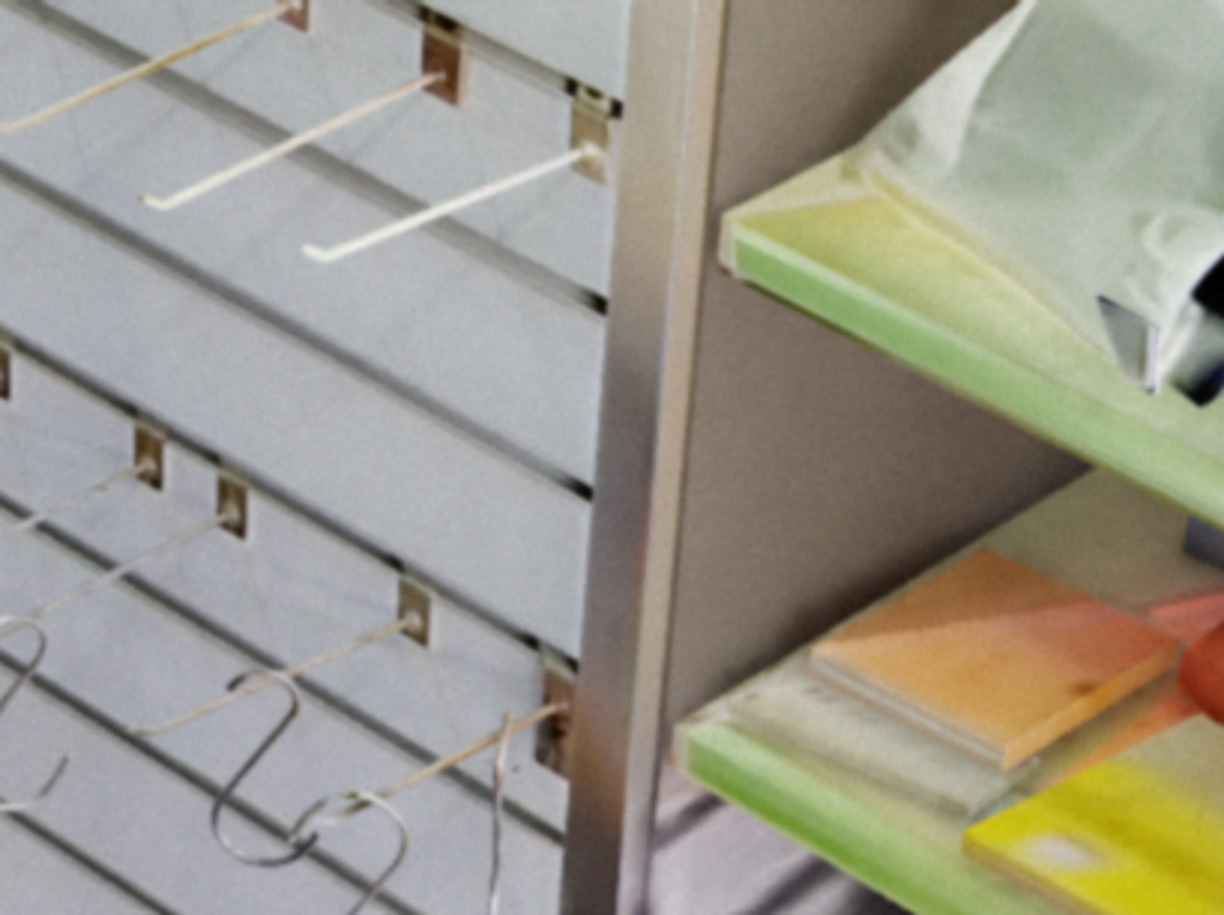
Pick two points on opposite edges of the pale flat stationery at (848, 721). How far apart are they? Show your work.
True size ≈ 13.6 cm
Edge pixels: (755, 681), (1005, 789)
Size in the image = sqrt((1005 - 755)^2 + (789 - 681)^2) = 272 px
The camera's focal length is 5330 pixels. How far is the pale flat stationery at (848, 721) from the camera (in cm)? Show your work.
Distance from the camera = focal length * true size / size in the image = 5330 * 13.6 / 272 = 266.5 cm
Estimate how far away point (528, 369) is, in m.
2.502
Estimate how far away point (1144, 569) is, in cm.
266.8
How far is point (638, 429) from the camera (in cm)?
245.6
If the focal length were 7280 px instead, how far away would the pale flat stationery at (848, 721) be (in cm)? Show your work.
Distance from the camera = focal length * true size / size in the image = 7280 * 13.6 / 272 = 364.0 cm
